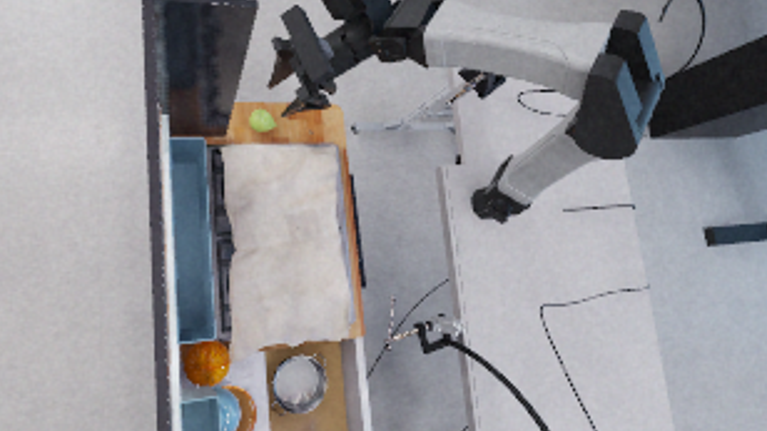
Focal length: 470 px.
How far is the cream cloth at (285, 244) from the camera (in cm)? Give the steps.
Physical size ~ 30.9 cm
Edges: (281, 147), (291, 346)
Size in the image = sqrt((291 - 281)**2 + (346 - 147)**2) = 199 px
Distance = focal length * physical size / size in the image = 470 * 30.9 / 199 = 73.0 cm
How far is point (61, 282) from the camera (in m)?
1.121
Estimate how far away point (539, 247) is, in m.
0.866
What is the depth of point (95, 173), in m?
1.183
